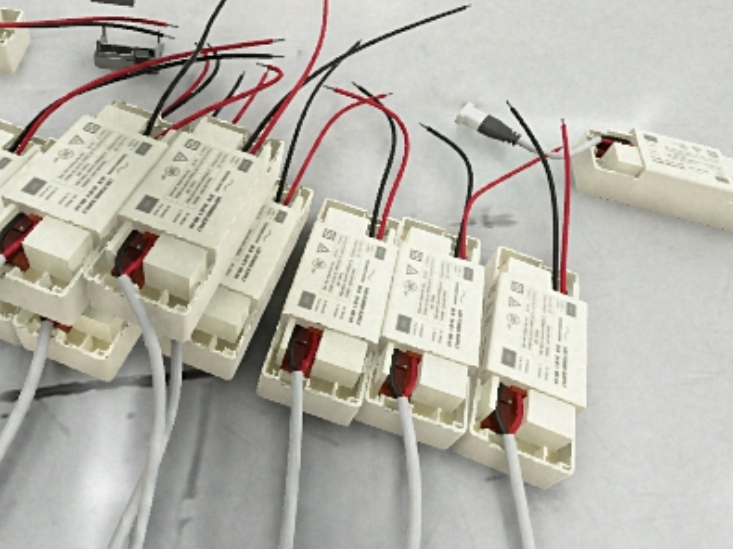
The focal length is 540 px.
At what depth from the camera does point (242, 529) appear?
18.7cm

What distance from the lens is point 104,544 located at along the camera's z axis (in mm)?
171

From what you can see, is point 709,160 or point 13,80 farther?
point 709,160

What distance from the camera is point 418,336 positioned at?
0.222 metres

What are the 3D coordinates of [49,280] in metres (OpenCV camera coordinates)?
(-0.112, 0.003, 0.174)

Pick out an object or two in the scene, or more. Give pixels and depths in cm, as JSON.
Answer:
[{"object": "led driver", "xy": [539, 319], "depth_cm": 24.4}]

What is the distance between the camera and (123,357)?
205 millimetres

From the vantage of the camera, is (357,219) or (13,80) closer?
(357,219)

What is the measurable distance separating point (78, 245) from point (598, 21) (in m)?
0.505

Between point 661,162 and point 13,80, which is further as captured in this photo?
point 661,162

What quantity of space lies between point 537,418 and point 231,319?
12.2 centimetres

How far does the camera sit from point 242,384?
218mm

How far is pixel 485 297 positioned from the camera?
26.4 centimetres

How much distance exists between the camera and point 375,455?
21.7 cm

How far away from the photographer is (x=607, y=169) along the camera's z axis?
34.6cm

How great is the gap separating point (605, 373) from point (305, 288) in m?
0.150

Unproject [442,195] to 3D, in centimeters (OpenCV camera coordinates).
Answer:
(4.0, -4.6, 32.0)

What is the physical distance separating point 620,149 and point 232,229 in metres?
0.252
